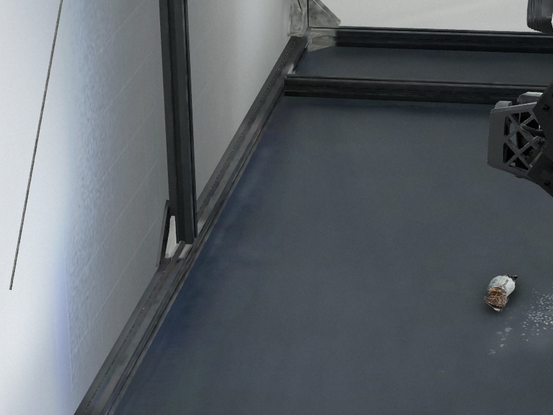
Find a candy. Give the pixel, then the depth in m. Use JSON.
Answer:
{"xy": [507, 282], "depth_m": 1.514}

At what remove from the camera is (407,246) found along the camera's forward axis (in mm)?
1615

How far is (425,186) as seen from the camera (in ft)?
5.694

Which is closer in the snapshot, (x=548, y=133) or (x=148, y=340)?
(x=548, y=133)

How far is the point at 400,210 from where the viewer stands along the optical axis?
168.6 centimetres

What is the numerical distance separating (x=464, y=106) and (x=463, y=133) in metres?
0.076

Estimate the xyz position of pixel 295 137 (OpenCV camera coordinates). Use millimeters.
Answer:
(20, -73, 1861)

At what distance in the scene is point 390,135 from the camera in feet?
6.097

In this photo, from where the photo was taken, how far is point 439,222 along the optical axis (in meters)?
1.659

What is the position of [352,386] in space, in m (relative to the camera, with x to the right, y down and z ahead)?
(0.059, 0.139, 1.389)

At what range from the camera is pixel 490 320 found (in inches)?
58.34

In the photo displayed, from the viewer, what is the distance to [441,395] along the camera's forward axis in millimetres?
1373

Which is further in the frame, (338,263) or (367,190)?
(367,190)

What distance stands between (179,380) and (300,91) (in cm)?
62.6

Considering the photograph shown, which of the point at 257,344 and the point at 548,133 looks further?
the point at 257,344

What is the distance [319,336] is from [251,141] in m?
0.391

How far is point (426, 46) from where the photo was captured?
2094 millimetres

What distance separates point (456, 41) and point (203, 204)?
21.18 inches
